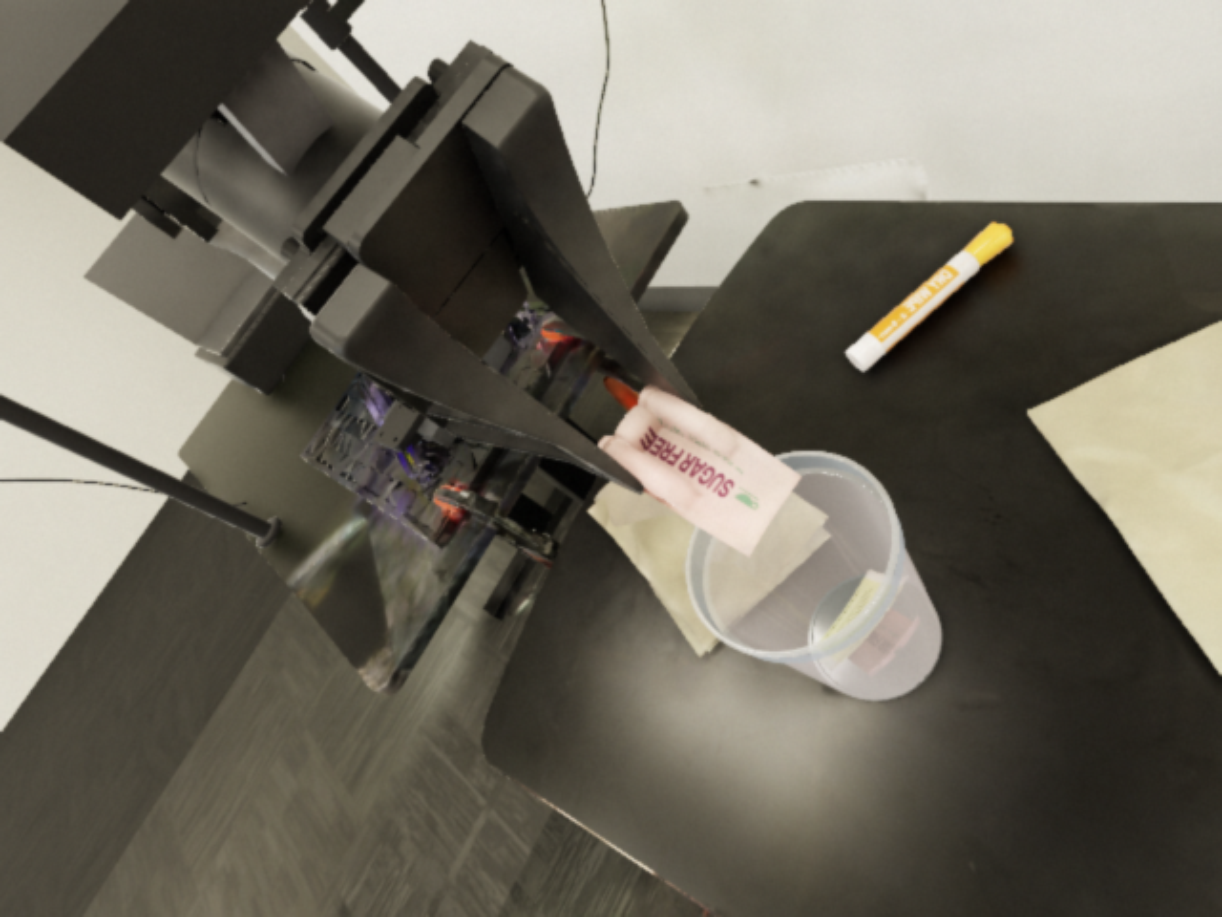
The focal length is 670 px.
The estimated distance from the clear plastic cup seen at column 791, row 579 to the pink packet seen at column 674, row 438 is 6 in.
